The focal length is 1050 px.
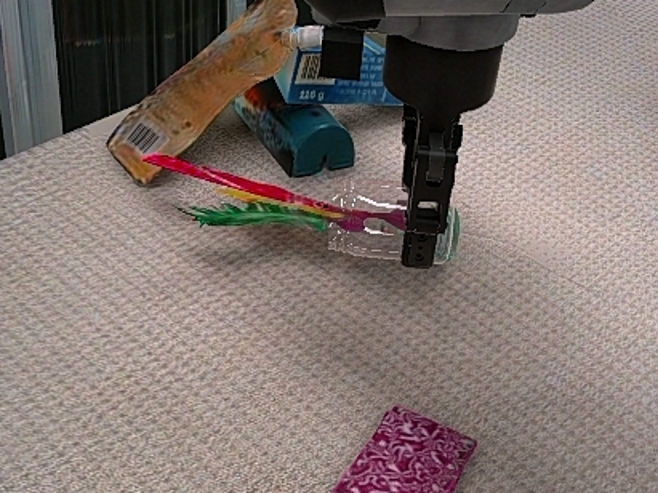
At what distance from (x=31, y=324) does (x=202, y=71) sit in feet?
0.864

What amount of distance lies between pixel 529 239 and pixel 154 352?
30.9 cm

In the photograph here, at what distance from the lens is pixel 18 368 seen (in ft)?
2.171

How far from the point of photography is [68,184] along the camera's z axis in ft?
2.698

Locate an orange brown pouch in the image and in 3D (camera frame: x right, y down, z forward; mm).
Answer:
[181,104], at (-117, -112, 839)

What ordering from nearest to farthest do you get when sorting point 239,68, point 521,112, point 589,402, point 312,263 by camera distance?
1. point 589,402
2. point 312,263
3. point 239,68
4. point 521,112

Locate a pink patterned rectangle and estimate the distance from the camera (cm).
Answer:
[428, 461], 61.7 cm

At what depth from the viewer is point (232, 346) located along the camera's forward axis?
693 millimetres

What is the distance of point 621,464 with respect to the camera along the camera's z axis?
2.093 feet

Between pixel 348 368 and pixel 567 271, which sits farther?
pixel 567 271

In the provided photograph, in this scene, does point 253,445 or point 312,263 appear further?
point 312,263

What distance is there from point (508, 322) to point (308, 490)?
8.23 inches

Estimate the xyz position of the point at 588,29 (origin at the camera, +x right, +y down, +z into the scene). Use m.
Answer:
(0.279, -0.233, 1.128)

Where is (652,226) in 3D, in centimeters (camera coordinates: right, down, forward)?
(26.1, -1.6, 84.3)

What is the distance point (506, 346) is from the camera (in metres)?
0.715

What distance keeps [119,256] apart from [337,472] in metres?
0.244

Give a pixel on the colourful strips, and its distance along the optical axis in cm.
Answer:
(312, 213), 76.5 cm

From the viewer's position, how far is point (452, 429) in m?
0.639

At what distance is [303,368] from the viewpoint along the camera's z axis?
0.682m

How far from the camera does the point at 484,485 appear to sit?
61.7cm
